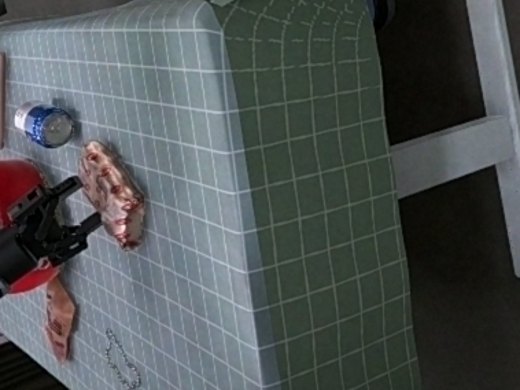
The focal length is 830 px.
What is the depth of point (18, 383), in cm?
203.4
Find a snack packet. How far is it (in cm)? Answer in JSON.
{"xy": [124, 205], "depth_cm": 114.3}
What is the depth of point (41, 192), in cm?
114.2
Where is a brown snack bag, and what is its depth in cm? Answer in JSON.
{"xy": [59, 346], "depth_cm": 157.0}
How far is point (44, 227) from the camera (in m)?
1.166
